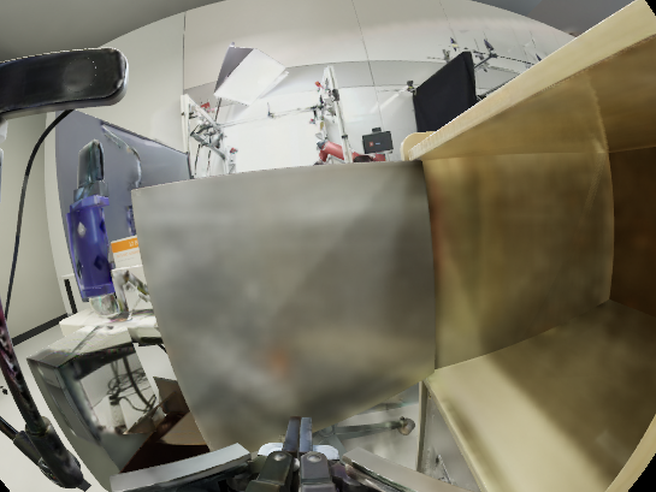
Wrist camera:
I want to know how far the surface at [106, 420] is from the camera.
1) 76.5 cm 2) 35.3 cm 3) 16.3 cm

2)

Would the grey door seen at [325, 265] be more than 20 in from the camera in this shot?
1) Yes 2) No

2)

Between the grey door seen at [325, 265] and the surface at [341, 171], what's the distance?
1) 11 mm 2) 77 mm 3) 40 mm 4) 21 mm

2)

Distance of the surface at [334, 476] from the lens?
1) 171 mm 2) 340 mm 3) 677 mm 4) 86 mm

4)

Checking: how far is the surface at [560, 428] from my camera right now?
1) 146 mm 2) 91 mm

1)

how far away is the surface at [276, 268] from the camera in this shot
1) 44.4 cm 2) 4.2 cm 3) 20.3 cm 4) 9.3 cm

3)

